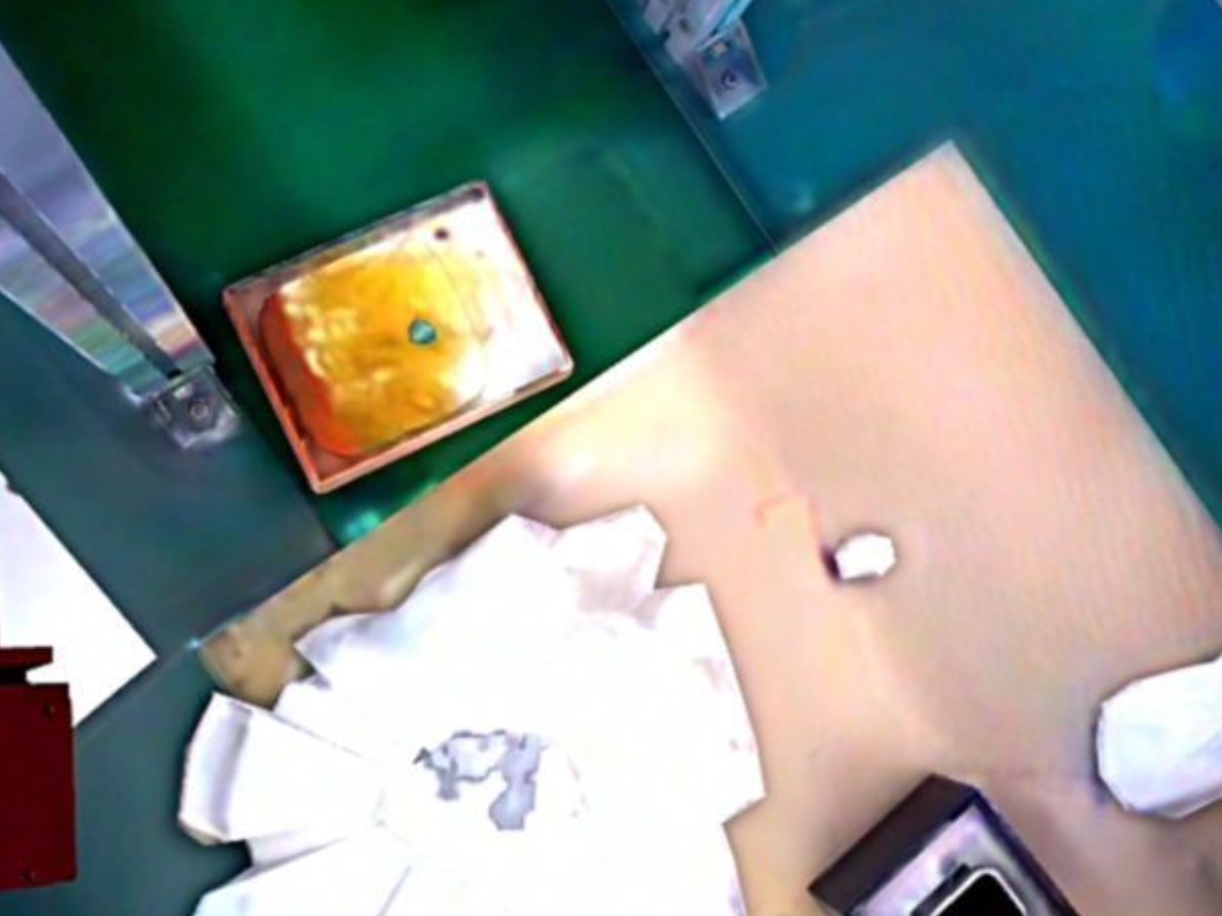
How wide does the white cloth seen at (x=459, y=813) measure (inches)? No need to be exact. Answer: Approximately 3 inches.
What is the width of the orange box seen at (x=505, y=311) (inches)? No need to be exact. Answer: Approximately 6 inches.
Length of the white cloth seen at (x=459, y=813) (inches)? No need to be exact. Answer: Approximately 5 inches.
